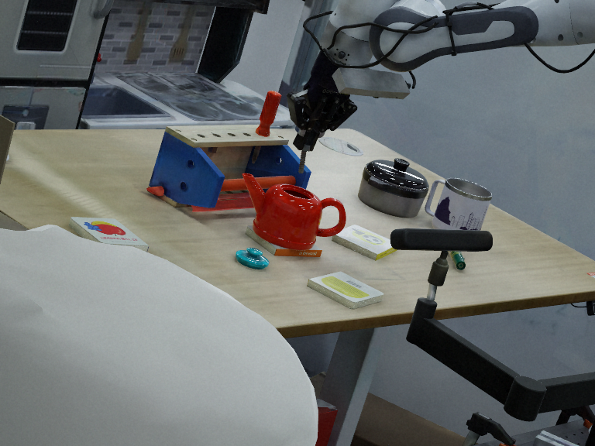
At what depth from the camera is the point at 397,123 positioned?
16.045 ft

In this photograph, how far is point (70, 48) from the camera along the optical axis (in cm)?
398.9

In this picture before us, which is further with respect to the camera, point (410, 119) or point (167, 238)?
point (410, 119)

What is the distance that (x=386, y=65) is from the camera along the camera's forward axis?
3.325 metres

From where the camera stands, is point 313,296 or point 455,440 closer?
point 313,296

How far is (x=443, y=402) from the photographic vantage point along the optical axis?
16.075 ft

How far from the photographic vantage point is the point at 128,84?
14.600 ft

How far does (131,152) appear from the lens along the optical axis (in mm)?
3807

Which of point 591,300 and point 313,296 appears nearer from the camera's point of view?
point 313,296

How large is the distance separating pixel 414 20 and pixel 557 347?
5.276ft

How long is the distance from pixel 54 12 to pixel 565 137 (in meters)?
1.289

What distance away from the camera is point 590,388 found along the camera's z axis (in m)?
3.073

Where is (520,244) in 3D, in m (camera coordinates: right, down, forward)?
(0.418, 0.040, 4.008)

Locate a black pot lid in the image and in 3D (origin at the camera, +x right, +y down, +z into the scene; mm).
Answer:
(388, 169), at (168, -98, 3934)

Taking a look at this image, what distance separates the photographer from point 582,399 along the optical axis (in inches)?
120.85

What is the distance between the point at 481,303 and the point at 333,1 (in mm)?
1500

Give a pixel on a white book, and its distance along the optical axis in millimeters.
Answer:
(328,284), 3421 millimeters

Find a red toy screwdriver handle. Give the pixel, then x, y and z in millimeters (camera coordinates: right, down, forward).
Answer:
[265, 114], at (-56, -187, 3702)

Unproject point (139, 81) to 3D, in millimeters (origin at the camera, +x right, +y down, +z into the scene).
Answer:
(-331, -297, 4491)

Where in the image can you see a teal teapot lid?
(256, 259)

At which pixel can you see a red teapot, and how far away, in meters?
[276,218], 3.511 meters

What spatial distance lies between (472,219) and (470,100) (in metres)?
0.945

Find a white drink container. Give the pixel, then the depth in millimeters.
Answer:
[468, 210], 3873 millimeters
